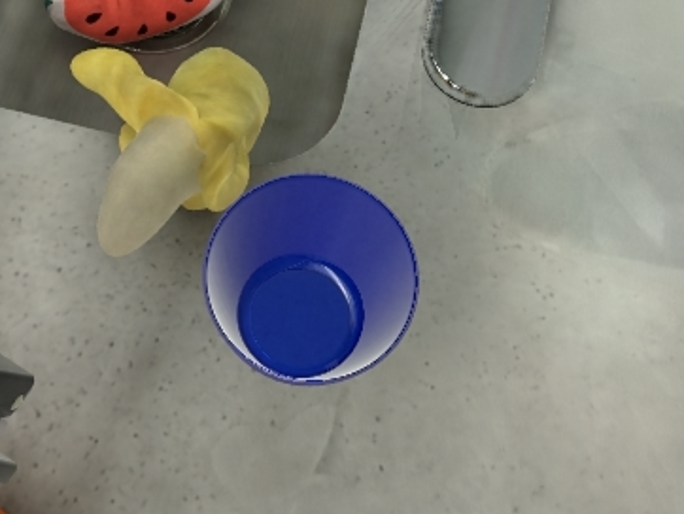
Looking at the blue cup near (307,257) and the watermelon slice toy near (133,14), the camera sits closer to the blue cup.
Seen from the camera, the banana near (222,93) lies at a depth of 13.3in.
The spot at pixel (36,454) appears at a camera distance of 12.8in.
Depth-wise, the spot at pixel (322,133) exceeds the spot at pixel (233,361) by 7.7in.
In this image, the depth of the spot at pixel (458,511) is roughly 13.3in.
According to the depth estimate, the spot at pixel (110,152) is 14.5in from the camera.
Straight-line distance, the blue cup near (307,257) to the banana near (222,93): 3.2in.
